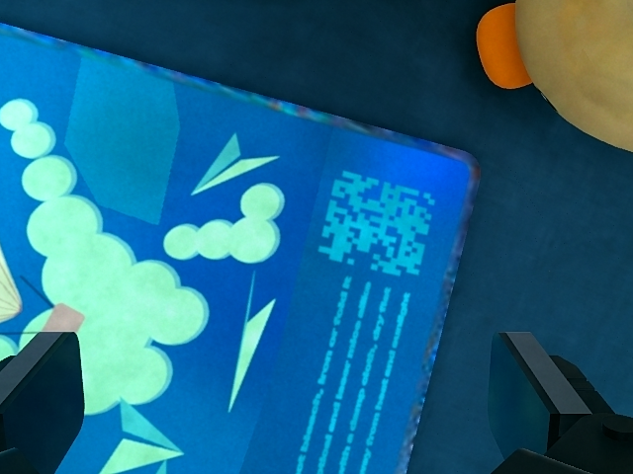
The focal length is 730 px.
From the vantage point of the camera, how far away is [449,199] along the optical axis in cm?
24.7

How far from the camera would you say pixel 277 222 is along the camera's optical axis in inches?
9.34

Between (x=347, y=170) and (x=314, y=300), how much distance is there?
0.147 feet

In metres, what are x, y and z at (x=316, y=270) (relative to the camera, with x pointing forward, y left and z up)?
(0.241, 0.000, -0.011)

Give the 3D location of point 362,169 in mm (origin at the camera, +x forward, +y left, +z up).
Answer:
(241, -15, 22)

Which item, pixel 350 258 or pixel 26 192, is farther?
pixel 350 258

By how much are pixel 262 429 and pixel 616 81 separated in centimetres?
15.1

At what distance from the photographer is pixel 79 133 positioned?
22.4 cm

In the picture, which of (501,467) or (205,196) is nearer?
(501,467)

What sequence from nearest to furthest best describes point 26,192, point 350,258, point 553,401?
1. point 553,401
2. point 26,192
3. point 350,258

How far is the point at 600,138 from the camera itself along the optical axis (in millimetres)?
217

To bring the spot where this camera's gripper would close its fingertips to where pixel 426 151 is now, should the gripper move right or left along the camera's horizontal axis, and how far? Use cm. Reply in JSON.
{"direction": "right", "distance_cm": 4.4}

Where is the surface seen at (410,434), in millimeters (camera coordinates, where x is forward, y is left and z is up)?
(251, -33, -68)

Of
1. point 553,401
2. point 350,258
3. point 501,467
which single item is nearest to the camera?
point 501,467

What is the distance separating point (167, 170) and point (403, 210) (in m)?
0.079

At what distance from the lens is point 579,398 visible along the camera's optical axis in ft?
0.388

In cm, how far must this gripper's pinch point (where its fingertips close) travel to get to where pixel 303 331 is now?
8.4

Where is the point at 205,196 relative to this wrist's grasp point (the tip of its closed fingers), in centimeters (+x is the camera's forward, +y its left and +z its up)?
(7.5, 2.9, 4.0)

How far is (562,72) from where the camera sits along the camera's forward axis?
0.660ft

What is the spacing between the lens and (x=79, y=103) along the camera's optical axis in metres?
0.224

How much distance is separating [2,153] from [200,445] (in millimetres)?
111

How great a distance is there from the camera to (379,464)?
249 millimetres

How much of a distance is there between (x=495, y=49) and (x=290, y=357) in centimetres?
11.8

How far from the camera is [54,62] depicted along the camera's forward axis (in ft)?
0.726

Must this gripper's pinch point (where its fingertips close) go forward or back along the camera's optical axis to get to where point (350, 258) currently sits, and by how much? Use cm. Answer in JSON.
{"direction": "forward", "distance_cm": 8.5}

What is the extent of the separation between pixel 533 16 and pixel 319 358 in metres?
0.125

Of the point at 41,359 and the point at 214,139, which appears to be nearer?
the point at 41,359
